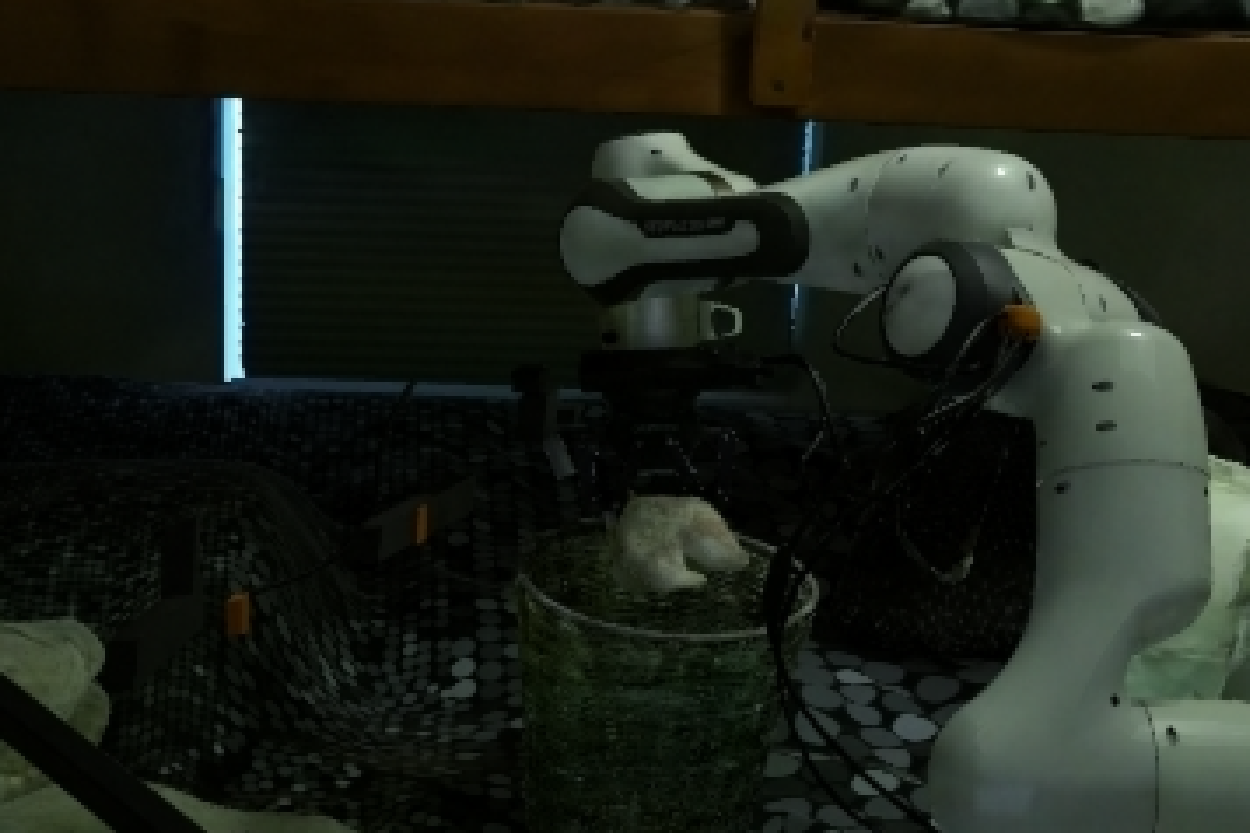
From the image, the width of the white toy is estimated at 8 centimeters.
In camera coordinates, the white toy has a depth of 201 centimeters.
